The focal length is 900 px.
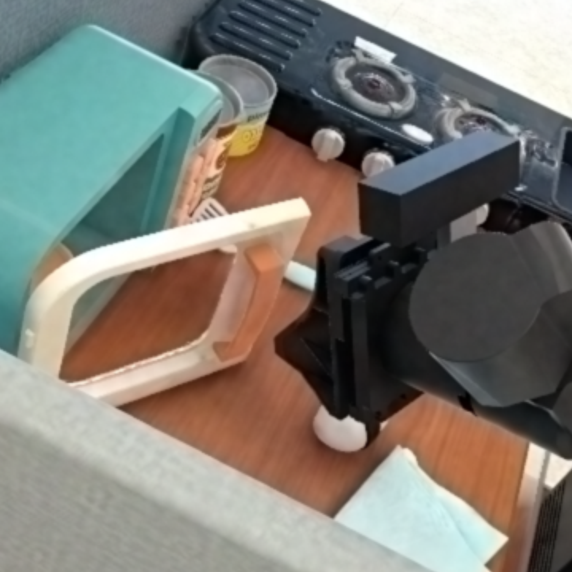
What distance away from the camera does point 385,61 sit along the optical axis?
85.2 cm

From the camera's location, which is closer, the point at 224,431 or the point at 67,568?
the point at 67,568

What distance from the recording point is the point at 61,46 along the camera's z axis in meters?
0.554

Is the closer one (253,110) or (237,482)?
(237,482)

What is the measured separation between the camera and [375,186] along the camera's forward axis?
38.8cm

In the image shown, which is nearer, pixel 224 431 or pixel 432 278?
pixel 432 278

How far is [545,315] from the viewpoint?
0.335m

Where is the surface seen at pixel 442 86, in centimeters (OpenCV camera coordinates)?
(15.1, -19.3, 85.1)

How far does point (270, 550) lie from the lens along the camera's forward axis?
0.337 meters

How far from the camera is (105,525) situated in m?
0.364

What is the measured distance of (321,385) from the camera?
51.4 cm

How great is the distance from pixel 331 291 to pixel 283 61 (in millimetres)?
405

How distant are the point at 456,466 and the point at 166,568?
30.1 cm

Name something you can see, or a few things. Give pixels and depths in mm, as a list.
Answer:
- teal toy microwave [15, 188]: 470 mm

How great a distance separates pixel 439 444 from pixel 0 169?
1.116ft

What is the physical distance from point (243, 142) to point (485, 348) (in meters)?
0.457

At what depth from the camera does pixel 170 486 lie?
342 millimetres

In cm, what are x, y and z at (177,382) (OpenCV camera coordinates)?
(-6.8, 6.0, 59.2)
